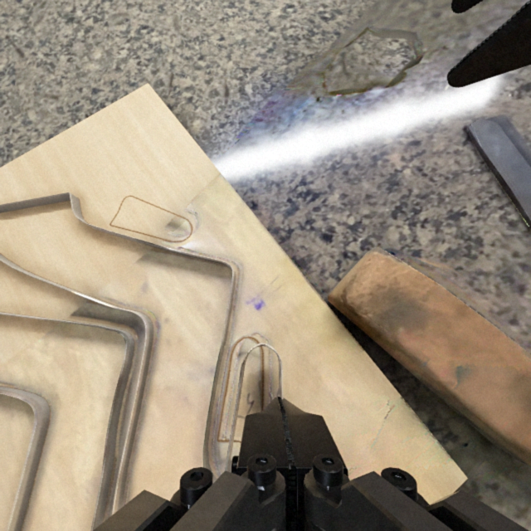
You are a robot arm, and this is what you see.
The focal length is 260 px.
So how far away from us is the brown block at (401,307) in this picture?
It's 13.9 centimetres away.
In the wrist camera image, does the gripper need to move up or down to point straight at the flat metal strip at (505,168)?
Nudge it up.
The brown block at (401,307), left of the hand or right of it?
That's right.
Left of the end effector or right of it, where's the flat metal strip at (505,168)?
The answer is right.
